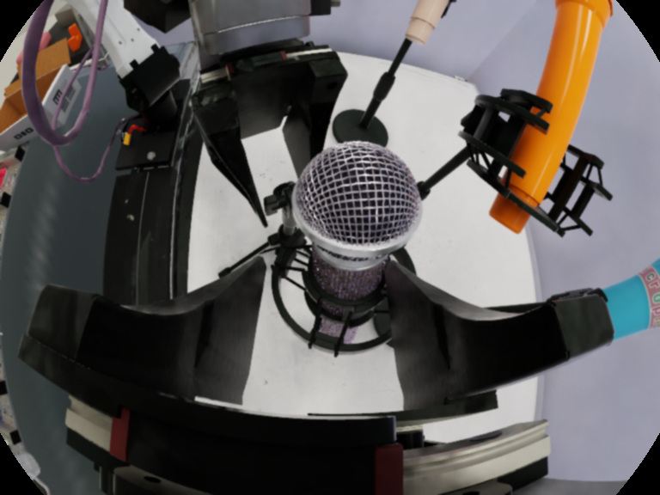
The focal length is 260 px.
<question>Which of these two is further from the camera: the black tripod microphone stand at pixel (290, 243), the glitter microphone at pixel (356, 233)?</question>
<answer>the black tripod microphone stand</answer>
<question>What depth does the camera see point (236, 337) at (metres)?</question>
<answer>0.101 m</answer>
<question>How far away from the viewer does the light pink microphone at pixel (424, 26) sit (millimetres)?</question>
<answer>187 mm</answer>
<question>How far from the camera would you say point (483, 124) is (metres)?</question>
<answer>0.118 m</answer>
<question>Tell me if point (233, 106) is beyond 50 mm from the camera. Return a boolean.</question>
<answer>true</answer>
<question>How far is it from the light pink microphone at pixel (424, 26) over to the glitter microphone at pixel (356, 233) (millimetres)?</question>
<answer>258 mm</answer>
